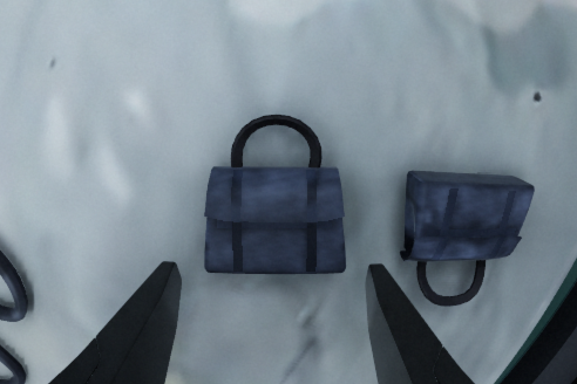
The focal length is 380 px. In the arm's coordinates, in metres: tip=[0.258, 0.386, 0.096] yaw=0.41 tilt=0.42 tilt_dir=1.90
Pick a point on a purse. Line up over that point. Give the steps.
Purse: pixel (297, 206)
Spot straight below the gripper: (272, 266)
Offset right in the image: about 0.008 m
Offset up in the image: about 0.021 m
Image right, in the arm's axes = (cos(yaw), sin(yaw)) = (cos(0.41), sin(0.41)) = (0.917, 0.399)
Image up, in the arm's axes = (-sin(yaw), cos(yaw)) = (-0.399, 0.917)
Move = offset right * image right + offset up * image up = 0.008 * (0.917, 0.399) + 0.021 * (-0.399, 0.917) = (-0.001, 0.022) m
Goal = tip + move = (0.258, 0.386) + (-0.001, 0.022) = (0.257, 0.408) m
Length of the move = sqrt((-0.001)^2 + 0.022^2) = 0.022 m
Lined up to begin with (within 0.02 m)? 0.022 >= 0.02, so no
